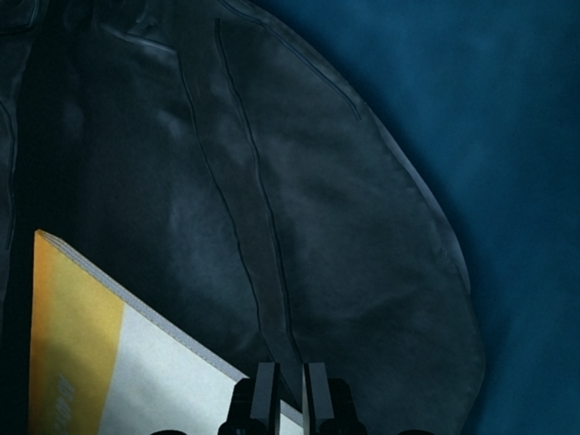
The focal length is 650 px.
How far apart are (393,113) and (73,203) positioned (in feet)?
0.548

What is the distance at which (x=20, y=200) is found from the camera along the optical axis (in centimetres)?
33.1

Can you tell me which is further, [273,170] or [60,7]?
[60,7]

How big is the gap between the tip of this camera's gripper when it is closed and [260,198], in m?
0.069

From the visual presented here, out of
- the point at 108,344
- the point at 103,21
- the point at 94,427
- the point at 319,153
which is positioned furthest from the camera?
the point at 94,427

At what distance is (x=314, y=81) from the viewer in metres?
0.221

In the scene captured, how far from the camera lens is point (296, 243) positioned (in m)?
0.229

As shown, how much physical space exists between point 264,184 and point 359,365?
2.88 inches

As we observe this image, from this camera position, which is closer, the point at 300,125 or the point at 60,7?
the point at 300,125

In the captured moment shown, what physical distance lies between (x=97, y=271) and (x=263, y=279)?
76mm

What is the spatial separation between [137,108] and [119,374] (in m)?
0.115

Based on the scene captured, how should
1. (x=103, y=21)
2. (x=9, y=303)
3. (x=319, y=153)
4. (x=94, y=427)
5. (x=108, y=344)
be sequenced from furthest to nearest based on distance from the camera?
(x=9, y=303) > (x=94, y=427) > (x=108, y=344) > (x=103, y=21) > (x=319, y=153)

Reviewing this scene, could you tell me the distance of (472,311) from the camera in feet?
0.766

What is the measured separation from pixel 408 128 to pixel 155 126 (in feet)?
0.334

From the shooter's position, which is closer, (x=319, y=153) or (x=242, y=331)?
(x=319, y=153)

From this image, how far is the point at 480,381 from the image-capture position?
23.4cm

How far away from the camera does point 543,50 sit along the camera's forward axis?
21.0 cm

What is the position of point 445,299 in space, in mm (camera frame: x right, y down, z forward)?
(56, 29, 231)

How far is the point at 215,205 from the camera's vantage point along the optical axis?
0.269m

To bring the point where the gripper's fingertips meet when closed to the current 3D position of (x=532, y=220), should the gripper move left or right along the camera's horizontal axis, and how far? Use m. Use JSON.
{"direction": "right", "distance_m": 0.086}

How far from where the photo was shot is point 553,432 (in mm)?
258

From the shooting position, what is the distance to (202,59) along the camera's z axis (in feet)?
0.720

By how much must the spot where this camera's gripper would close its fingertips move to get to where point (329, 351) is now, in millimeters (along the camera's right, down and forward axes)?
(13, -10, 25)

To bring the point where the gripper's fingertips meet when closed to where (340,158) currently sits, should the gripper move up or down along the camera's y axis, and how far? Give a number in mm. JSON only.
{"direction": "up", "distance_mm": 77}

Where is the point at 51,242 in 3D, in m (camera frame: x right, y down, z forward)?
(-0.098, 0.010, 0.268)

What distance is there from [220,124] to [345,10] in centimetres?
6.1

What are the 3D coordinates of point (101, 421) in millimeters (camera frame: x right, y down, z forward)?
(-91, 99, 315)
